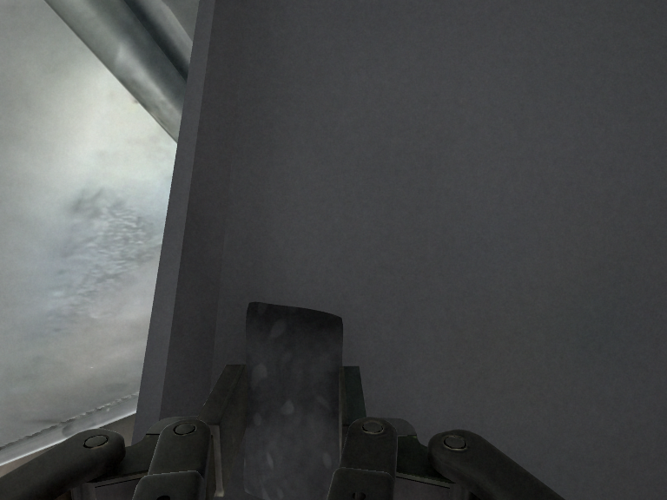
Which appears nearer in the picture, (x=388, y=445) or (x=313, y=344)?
(x=388, y=445)

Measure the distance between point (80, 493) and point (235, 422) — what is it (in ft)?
0.15

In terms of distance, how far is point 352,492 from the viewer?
87 mm

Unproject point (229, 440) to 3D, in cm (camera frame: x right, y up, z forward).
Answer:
(-2.9, -5.3, 13.5)

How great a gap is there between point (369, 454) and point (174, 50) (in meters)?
0.44

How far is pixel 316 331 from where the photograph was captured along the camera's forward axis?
0.533ft

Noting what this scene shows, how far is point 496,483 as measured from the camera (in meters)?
0.10

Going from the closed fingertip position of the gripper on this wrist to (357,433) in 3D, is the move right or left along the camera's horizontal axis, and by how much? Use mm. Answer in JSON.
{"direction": "right", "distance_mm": 19}

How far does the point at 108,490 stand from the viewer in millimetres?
106

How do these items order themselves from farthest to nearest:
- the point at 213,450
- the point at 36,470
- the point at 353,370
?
the point at 353,370 → the point at 213,450 → the point at 36,470

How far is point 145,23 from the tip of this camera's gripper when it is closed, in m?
0.38

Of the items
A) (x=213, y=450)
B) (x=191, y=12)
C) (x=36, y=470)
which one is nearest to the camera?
(x=36, y=470)

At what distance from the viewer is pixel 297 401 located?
6.26 inches

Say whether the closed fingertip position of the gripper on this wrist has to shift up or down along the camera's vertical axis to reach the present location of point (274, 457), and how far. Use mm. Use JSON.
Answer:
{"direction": "down", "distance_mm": 19}

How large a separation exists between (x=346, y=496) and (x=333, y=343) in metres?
0.08

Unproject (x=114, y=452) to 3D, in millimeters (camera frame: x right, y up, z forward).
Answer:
(-48, -45, 108)

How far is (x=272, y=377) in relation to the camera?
0.531 ft

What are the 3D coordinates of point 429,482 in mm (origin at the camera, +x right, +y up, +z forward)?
(21, -51, 107)

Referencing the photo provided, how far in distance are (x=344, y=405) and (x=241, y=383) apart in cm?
3.6

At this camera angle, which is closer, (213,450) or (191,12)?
(213,450)

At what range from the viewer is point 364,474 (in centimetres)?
9.2

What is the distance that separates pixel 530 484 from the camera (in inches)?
3.78

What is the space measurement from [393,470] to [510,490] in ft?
0.07

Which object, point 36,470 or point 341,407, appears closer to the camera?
point 36,470

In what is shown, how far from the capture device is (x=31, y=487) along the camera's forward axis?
0.311 ft

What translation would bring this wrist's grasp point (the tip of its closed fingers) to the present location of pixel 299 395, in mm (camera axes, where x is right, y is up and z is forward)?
(2, 0, -3)

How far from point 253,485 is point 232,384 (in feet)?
0.13
